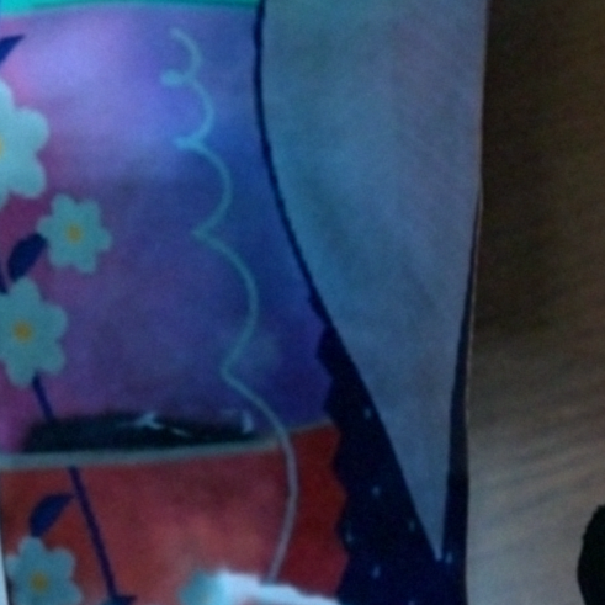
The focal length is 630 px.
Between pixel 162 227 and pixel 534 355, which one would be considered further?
pixel 534 355

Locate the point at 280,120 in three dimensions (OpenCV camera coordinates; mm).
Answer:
(-3, -21, 73)

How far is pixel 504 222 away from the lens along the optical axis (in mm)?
136

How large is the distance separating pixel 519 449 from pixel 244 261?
9.3 centimetres

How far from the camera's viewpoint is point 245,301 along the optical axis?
7.3 centimetres

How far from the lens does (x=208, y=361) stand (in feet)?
0.240

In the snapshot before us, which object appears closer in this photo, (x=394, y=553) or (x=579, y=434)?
(x=394, y=553)

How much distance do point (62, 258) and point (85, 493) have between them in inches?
1.13

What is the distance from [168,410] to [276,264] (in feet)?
0.071

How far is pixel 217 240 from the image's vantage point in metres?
0.073

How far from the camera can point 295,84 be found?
7.3cm

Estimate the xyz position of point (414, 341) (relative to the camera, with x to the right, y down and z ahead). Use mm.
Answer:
(13, 5, 74)

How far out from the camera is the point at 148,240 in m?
0.073

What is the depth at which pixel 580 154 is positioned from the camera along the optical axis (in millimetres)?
136

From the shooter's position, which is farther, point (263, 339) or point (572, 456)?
point (572, 456)

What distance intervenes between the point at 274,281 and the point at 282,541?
31 mm

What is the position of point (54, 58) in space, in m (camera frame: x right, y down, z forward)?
(-0.029, -0.029, 0.073)

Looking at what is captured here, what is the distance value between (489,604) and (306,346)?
10.1 centimetres

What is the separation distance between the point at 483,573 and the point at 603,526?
0.062m

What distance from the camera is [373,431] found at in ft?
0.241

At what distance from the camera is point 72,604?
0.075 meters
